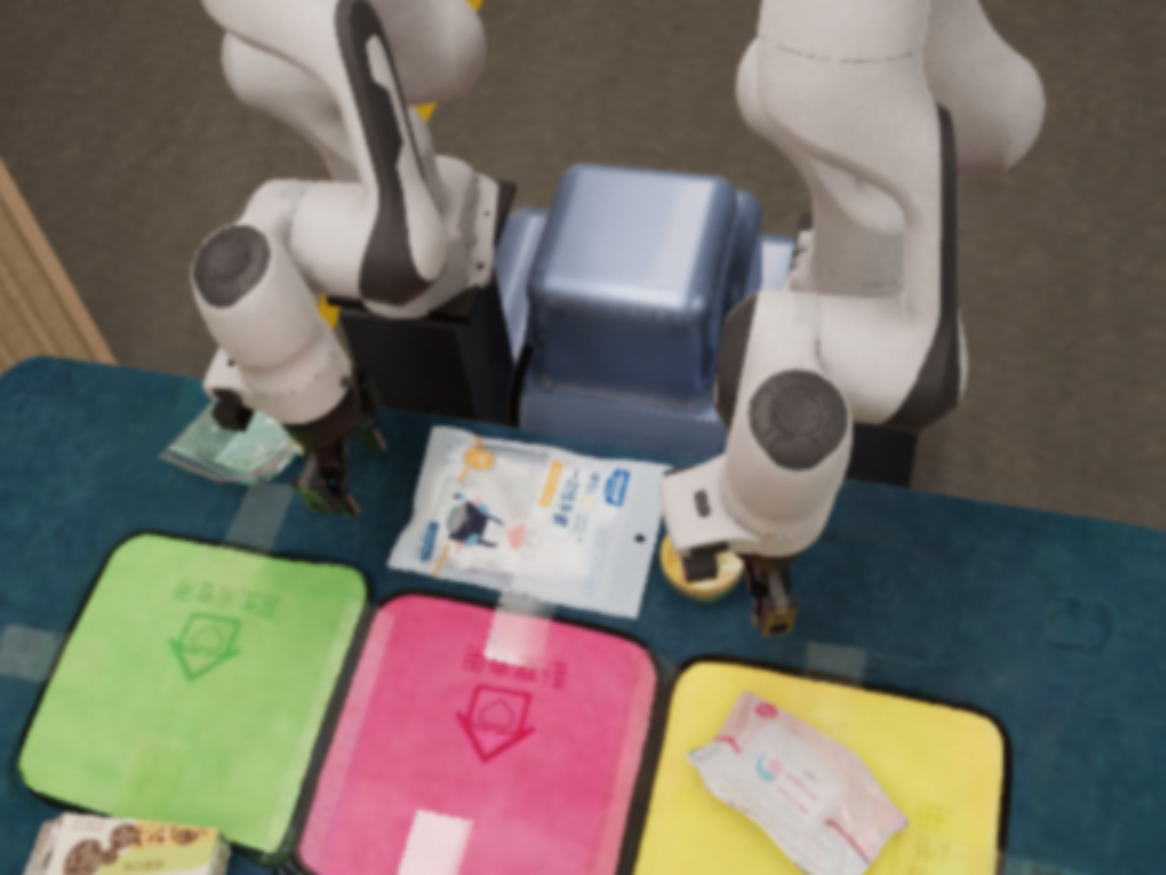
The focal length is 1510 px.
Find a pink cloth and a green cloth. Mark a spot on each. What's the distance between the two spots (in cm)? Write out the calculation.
Pink cloth: at (450, 775), depth ≈ 136.4 cm
Green cloth: at (184, 653), depth ≈ 148.5 cm
Offset across the image ≈ 27.4 cm
Depth offset = 148.5 − 136.4 = 12.1 cm
Total distance = √(offset across the image² + depth offset²) = √(27.4² + 12.1²) = 30.0 cm
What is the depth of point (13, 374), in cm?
174.2
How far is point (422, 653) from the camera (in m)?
1.441
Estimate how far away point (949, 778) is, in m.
1.287
